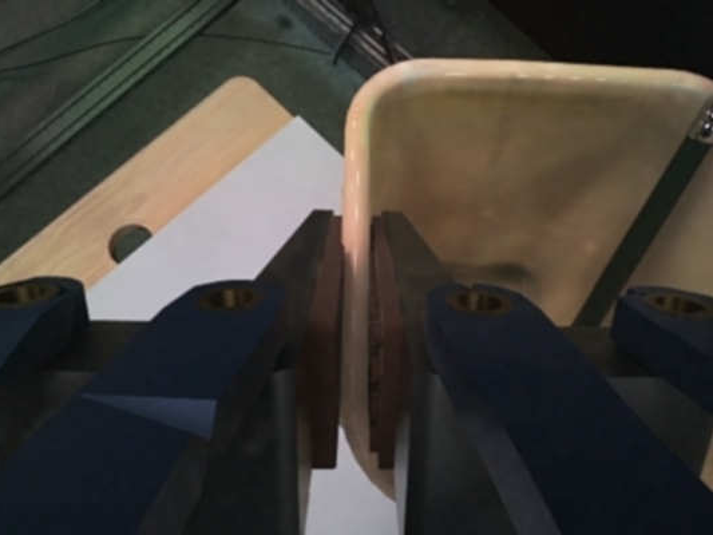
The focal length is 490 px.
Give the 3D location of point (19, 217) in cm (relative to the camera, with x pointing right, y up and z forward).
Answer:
(-85.0, 12.7, 125.7)

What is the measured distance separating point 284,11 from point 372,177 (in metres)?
1.523

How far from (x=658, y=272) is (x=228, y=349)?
0.115 metres

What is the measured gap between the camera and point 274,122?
628mm

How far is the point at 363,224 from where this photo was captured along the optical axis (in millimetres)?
82

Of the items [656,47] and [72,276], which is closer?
[72,276]

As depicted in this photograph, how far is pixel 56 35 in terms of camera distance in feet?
4.527

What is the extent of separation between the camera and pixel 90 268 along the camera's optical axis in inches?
22.56

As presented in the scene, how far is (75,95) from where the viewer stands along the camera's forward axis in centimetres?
131.9

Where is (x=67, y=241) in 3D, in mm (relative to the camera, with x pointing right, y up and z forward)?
(-337, 30, 579)

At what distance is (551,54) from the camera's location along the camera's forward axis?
142.6cm

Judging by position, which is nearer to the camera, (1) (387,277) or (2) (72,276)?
(1) (387,277)

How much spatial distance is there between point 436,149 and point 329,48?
4.714 feet

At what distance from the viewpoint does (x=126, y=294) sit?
1.799 ft

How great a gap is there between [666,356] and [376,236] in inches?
2.12

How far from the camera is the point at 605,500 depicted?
0.022 m

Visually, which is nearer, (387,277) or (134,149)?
(387,277)
